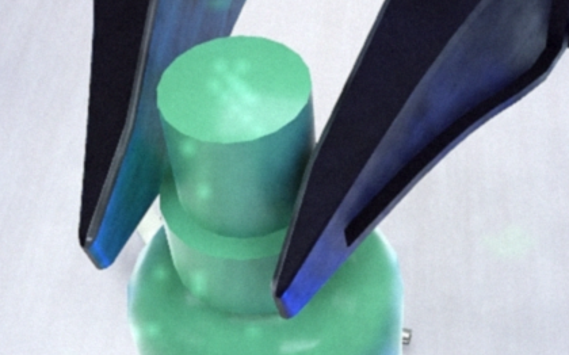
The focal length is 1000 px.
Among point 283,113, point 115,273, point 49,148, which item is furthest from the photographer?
point 49,148

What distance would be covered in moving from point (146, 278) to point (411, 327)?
0.206 m

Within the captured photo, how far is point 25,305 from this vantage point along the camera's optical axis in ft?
1.172

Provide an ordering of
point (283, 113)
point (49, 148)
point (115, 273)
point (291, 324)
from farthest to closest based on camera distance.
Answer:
point (49, 148) → point (115, 273) → point (291, 324) → point (283, 113)

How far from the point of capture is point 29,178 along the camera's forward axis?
398 millimetres

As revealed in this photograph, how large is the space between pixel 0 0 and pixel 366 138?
1.237 feet

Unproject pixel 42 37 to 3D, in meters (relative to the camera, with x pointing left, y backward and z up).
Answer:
(0.110, -0.455, 0.064)

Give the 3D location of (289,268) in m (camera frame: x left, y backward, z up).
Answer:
(-0.001, -0.128, -0.012)

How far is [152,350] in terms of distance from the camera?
0.529 ft

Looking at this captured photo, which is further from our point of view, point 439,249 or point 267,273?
point 439,249

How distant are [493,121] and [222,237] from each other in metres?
0.299

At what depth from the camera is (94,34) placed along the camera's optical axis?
14.6cm

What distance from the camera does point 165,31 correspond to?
0.150 meters

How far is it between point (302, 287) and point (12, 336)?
0.240 meters

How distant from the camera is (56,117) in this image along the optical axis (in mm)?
421

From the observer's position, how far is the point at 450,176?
40.4 centimetres

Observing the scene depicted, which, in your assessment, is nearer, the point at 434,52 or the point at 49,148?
the point at 434,52

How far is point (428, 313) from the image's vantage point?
0.360 meters

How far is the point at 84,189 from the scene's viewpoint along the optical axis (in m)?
0.138

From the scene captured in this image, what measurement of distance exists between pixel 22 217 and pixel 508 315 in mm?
186

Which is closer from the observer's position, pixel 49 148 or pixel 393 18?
pixel 393 18

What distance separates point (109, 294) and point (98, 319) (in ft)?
0.036

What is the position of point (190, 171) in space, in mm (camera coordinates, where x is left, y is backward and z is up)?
(13, -137, 1)
